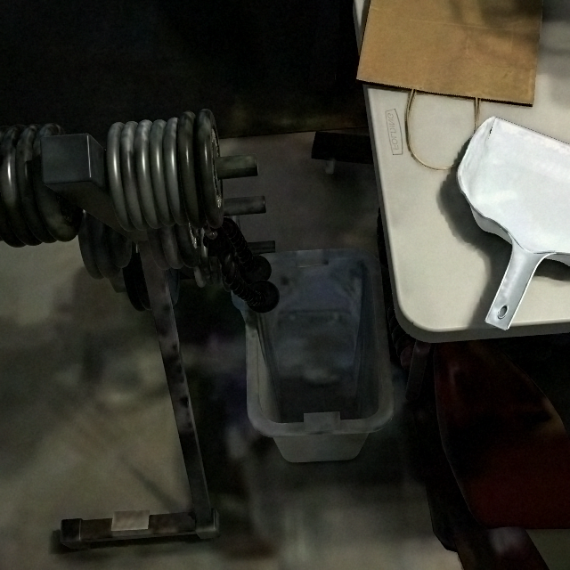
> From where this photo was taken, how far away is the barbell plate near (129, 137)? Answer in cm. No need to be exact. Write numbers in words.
eighty-six centimetres
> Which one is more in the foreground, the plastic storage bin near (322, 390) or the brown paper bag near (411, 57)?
the brown paper bag
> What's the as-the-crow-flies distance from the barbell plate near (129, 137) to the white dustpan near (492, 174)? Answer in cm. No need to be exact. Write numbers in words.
forty-nine centimetres
